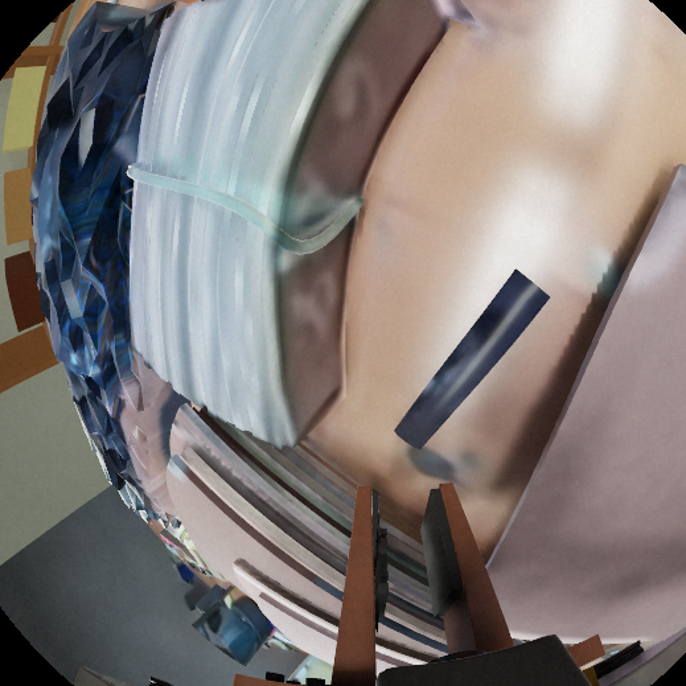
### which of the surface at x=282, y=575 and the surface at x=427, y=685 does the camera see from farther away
My answer is the surface at x=282, y=575.

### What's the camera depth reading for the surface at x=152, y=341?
Maybe 9.8 cm.

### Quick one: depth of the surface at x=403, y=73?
It's about 5.5 cm away.

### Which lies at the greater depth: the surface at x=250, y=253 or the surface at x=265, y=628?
The surface at x=265, y=628 is deeper.

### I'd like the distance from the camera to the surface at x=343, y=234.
Roughly 8.1 cm.

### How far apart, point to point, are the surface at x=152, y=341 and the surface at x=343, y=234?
Just about 7.7 cm.

